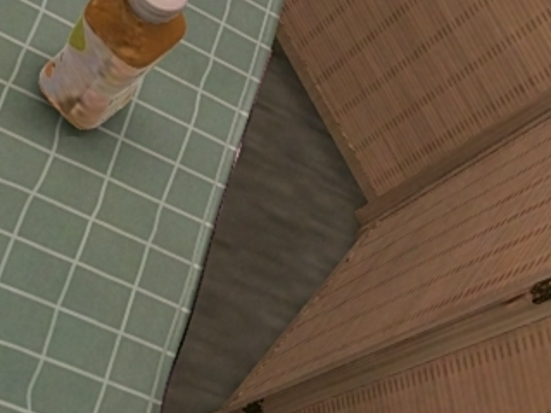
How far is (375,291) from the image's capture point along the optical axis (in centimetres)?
140.8

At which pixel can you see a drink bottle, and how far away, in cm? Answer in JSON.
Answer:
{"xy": [101, 33], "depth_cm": 72.9}

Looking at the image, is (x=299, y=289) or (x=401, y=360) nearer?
(x=401, y=360)

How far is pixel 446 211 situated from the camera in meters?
1.46

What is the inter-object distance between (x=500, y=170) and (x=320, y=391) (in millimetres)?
404

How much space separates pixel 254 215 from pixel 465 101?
1.371ft

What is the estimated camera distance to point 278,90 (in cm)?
187.1

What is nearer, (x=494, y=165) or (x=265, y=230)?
(x=494, y=165)

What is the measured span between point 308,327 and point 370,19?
19.81 inches

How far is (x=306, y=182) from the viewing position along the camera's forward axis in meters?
1.83

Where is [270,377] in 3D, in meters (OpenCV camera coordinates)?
(-0.007, 0.245, 1.481)

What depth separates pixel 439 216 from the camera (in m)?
1.47

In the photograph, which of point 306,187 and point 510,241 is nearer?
point 510,241

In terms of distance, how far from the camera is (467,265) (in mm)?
1175

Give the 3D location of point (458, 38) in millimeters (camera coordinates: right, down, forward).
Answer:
(273, -251, 1527)

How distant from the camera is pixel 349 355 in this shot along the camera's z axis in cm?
124.3

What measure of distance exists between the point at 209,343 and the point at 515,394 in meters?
0.75

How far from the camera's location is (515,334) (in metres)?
0.96
